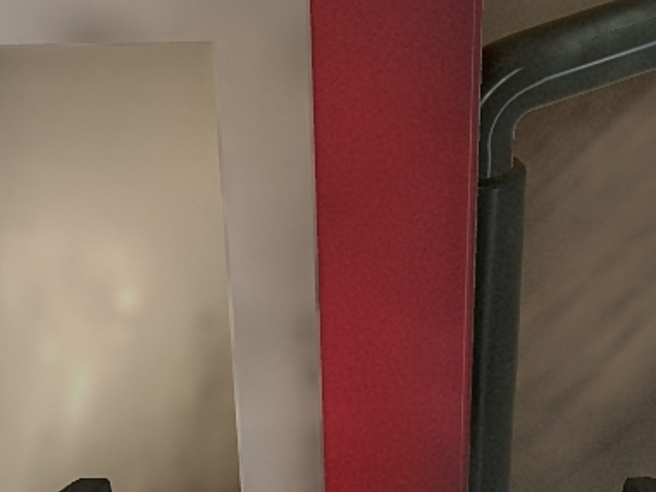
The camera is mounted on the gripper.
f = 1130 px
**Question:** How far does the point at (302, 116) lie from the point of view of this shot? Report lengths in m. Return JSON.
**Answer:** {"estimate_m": 0.063}

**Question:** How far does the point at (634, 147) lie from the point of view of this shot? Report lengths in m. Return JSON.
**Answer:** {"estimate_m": 0.152}

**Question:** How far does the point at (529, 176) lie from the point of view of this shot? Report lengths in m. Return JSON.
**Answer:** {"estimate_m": 0.156}

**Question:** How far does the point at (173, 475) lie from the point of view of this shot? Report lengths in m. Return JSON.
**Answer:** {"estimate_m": 0.179}

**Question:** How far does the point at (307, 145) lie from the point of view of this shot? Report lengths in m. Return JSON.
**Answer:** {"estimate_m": 0.064}

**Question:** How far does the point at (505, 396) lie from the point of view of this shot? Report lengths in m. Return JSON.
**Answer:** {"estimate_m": 0.119}

